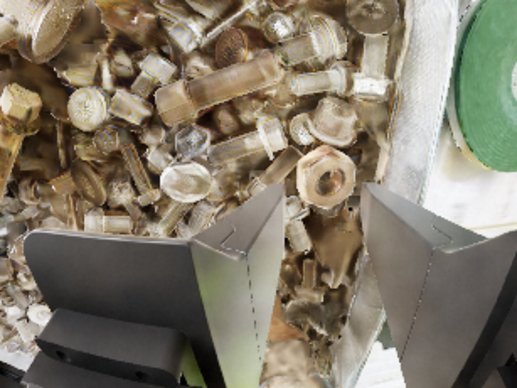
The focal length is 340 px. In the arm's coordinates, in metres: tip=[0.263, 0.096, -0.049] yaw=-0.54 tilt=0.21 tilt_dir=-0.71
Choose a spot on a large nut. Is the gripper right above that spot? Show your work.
Large nut: at (346, 174)
Going straight down, the gripper lands at: (319, 192)
Gap right in the image ~ 0.009 m
Gap up in the image ~ 0.006 m
Image right, in the arm's axes = (cos(yaw), sin(yaw)) = (cos(-0.54), sin(-0.54)) = (0.858, -0.514)
Image up, in the arm's axes = (-sin(yaw), cos(yaw)) = (0.514, 0.858)
Move = gap right * image right + gap up * image up = 0.009 * (0.858, -0.514) + 0.006 * (0.514, 0.858) = (0.011, 0.001) m
Goal = tip + move = (0.263, 0.096) + (0.011, 0.001) = (0.274, 0.097) m
Distance to move = sqrt(0.011**2 + 0.001**2) = 0.011 m
Lined up (within 0.02 m)? 0.011 < 0.02, so yes
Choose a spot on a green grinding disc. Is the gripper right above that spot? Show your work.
Green grinding disc: at (499, 123)
Going straight down, the gripper lands at: (319, 192)
Gap right in the image ~ 0.093 m
Gap up in the image ~ 0.016 m
Image right, in the arm's axes = (cos(yaw), sin(yaw)) = (cos(-0.54), sin(-0.54)) = (0.858, -0.514)
Image up, in the arm's axes = (-sin(yaw), cos(yaw)) = (0.514, 0.858)
Move = gap right * image right + gap up * image up = 0.093 * (0.858, -0.514) + 0.016 * (0.514, 0.858) = (0.088, -0.034) m
Goal = tip + move = (0.263, 0.096) + (0.088, -0.034) = (0.351, 0.062) m
Distance to move = sqrt(0.088**2 + (-0.034)**2) = 0.094 m
Lined up (within 0.02 m)? 0.094 >= 0.02, so no
